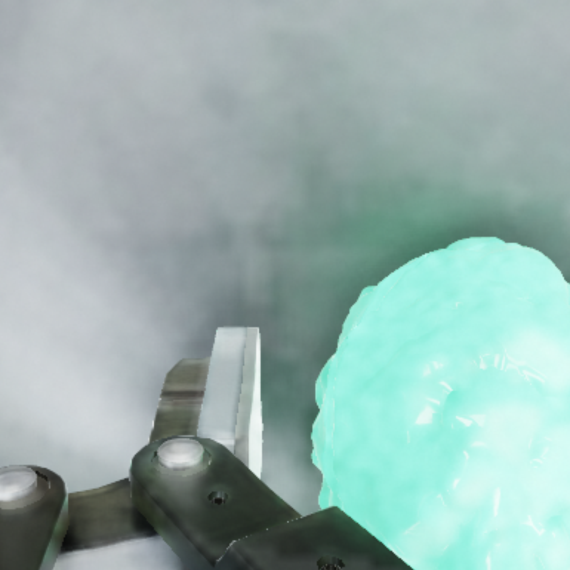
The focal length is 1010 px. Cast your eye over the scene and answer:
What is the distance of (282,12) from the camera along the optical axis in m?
0.141

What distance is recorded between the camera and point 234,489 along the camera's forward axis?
11.2cm

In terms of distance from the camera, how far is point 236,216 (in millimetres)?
161

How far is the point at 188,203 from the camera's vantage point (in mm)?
160

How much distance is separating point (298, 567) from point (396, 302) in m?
0.057

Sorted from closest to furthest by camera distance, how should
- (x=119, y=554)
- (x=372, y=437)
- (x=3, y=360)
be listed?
(x=119, y=554) < (x=372, y=437) < (x=3, y=360)

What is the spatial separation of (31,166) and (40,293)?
0.022m

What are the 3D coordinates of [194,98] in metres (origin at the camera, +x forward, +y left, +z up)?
(0.149, 0.013, 0.028)

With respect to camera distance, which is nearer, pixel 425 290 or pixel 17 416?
pixel 425 290

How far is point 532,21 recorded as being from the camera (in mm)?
141

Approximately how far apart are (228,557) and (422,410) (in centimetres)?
4.3

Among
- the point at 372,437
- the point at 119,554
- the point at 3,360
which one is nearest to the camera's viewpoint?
the point at 119,554

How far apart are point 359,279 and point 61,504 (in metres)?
0.073

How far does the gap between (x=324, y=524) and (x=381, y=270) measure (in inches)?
2.93

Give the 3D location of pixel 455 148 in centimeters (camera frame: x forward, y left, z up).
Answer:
(15.3, -2.6, 2.1)

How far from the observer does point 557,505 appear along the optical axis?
0.128m

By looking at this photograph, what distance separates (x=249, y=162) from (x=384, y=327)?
3.5 centimetres

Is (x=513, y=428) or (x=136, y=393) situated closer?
(x=513, y=428)

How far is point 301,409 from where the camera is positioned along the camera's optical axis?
182 millimetres

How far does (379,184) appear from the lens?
0.157 meters

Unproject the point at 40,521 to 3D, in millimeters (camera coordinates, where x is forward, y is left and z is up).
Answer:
(106, 25, -25)

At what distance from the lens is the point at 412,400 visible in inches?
5.17
